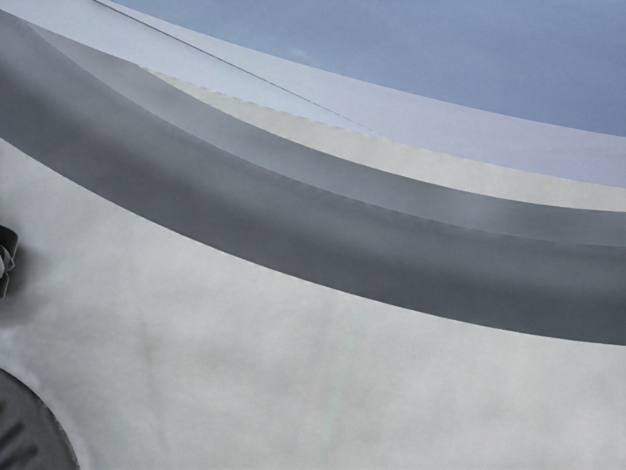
**How far is the surface at (16, 389) from where the picture was taken in m? Digits only.**
1.094

**How much distance separates the camera from the surface at (358, 405) in m? Digits only.**
1.087

**Range to the surface at (298, 424) in m? Digits only.**
1.085

**From the camera's point of view, which is nearer: the surface at (65, 305) or the surface at (290, 221)?**
surface at (290, 221)

**What is the distance between the camera and the surface at (52, 207) in m? Digits only.**
1.121

